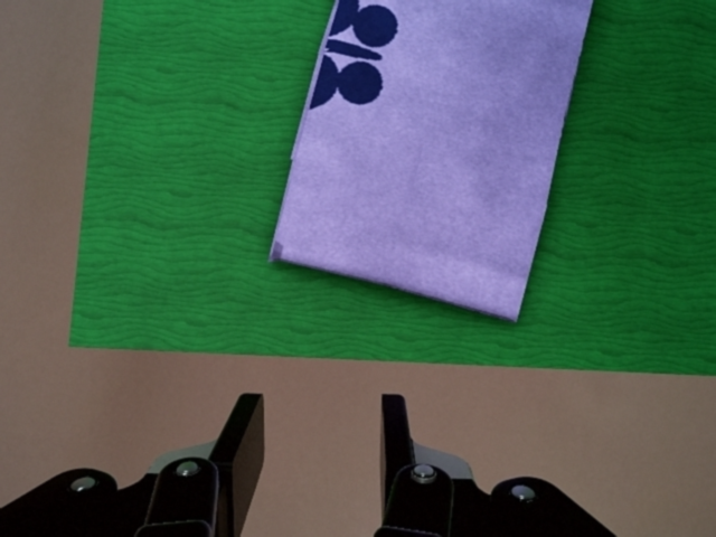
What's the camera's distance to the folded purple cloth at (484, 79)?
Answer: 0.365 m
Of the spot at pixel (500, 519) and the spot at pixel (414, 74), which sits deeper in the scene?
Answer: the spot at pixel (414, 74)
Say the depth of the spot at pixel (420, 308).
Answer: 0.360 m
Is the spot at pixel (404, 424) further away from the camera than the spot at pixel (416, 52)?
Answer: no
